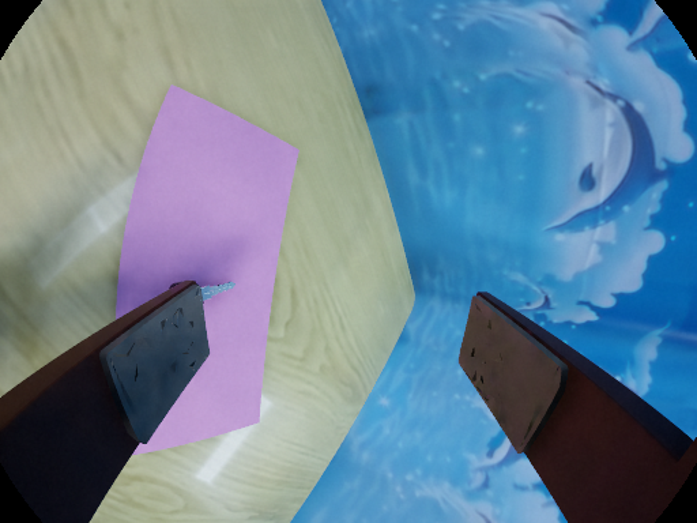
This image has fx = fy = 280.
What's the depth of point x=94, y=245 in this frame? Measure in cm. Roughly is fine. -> approximately 9 centimeters
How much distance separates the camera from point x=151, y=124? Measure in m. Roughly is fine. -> approximately 0.11 meters
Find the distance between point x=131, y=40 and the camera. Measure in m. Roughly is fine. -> approximately 0.08 meters
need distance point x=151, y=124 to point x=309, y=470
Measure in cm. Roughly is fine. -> approximately 35 centimeters
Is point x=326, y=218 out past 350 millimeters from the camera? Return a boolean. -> false
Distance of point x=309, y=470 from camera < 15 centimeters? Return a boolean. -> false
